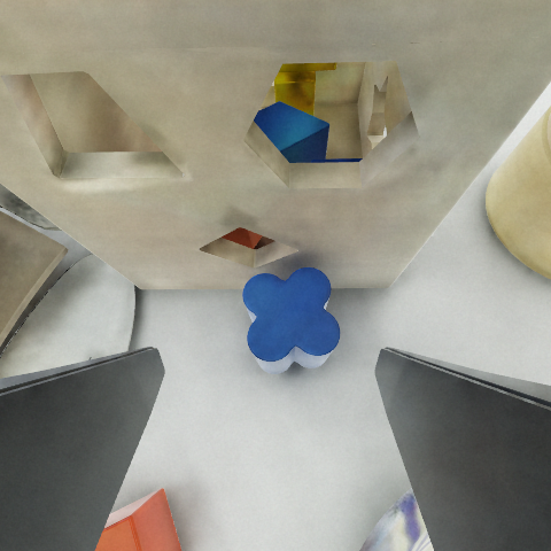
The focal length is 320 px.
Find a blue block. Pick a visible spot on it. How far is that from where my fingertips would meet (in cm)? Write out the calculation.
Where the fingertips would meet: pixel (269, 358), depth ≈ 9.7 cm
Blue block: pixel (299, 317), depth ≈ 12.4 cm
Ahead = object depth - fingertip depth = 12.4 - 9.7 = 2.7 cm
Right of the fingertips ≈ 1.1 cm
Down from the fingertips ≈ -0.9 cm
Total distance = sqrt(ahead^2 + right^2 + down^2) = sqrt(2.7^2 + 1.1^2 + (-0.9)^2) = 3.1 cm
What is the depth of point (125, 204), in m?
0.10
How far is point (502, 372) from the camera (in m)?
0.15
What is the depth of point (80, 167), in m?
0.09
